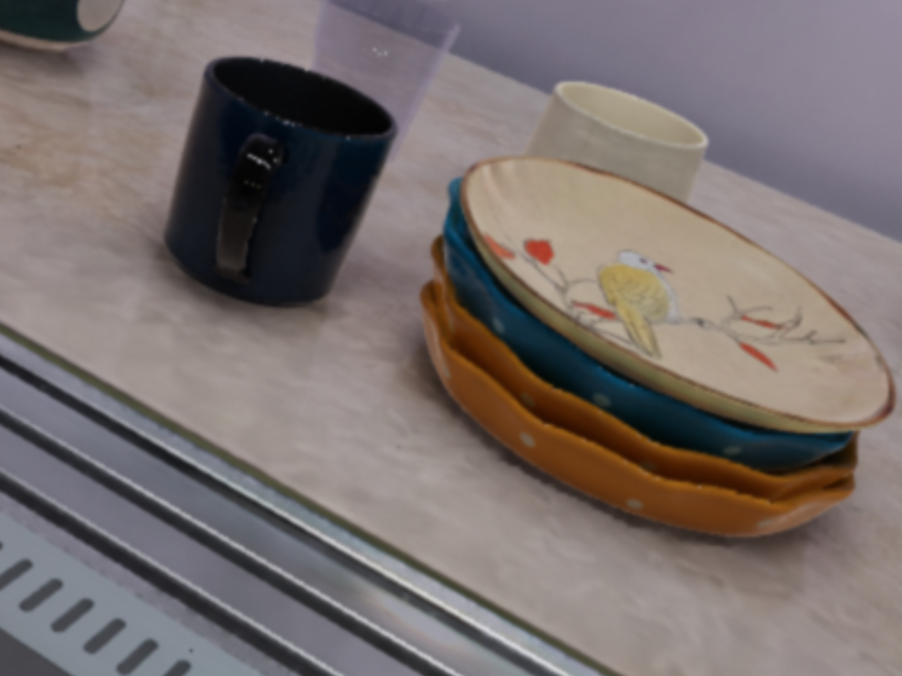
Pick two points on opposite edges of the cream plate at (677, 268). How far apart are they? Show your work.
Real size ≈ 19.3 cm
Edge pixels: (460, 192), (892, 408)
Apparent size = sqrt((892 - 460)^2 + (408 - 192)^2) = 483 px
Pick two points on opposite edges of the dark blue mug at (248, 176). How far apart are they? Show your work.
Real size ≈ 8.5 cm
Edge pixels: (181, 154), (364, 215)
Apparent size = sqrt((364 - 181)^2 + (215 - 154)^2) = 193 px
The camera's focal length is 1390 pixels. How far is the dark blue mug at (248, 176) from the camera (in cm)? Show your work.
Distance from the camera = focal length * real size / apparent size = 1390 * 8.5 / 193 = 61.2 cm
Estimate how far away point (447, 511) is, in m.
0.501
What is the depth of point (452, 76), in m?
1.102
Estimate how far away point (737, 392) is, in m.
0.553
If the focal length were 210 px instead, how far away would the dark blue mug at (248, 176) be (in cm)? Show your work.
Distance from the camera = focal length * real size / apparent size = 210 * 8.5 / 193 = 9.2 cm
